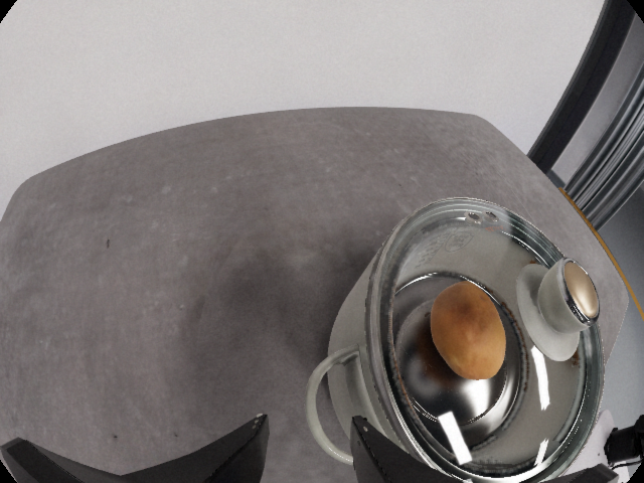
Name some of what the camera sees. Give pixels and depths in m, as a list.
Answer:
- clear glass lid [505, 309]: 0.122 m

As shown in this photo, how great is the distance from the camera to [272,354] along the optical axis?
0.244m

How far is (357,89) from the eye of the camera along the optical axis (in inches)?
21.97

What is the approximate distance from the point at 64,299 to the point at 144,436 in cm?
20.2

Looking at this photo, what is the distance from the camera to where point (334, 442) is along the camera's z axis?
19.9 centimetres

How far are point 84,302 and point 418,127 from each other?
719 mm

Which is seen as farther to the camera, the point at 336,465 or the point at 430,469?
the point at 336,465

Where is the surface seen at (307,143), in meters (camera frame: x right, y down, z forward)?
(-0.026, -0.177, 0.462)

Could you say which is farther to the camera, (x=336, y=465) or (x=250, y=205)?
(x=250, y=205)

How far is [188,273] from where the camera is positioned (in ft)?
0.925

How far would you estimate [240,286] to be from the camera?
0.283 m

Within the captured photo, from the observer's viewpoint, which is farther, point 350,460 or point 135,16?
point 135,16

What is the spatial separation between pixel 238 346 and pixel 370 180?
0.314m

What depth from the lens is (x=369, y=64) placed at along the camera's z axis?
0.512m

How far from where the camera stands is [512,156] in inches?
24.01

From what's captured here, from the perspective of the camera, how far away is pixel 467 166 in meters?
0.510

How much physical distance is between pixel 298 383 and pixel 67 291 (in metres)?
0.314

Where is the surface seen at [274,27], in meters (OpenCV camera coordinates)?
(-0.088, -0.394, 0.379)
